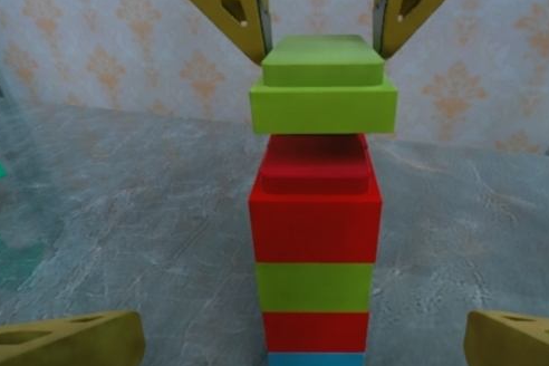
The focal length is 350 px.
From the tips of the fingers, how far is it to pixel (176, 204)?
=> 0.158 meters
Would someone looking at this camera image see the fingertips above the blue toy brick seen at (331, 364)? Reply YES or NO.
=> YES
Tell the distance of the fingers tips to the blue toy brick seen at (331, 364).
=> 0.027 meters
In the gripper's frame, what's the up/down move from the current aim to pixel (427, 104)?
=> up: 0.053 meters
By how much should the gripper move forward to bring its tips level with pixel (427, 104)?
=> 0.295 meters
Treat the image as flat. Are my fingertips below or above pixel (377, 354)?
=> above
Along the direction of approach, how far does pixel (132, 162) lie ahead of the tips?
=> 0.193 meters
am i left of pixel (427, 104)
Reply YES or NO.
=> YES
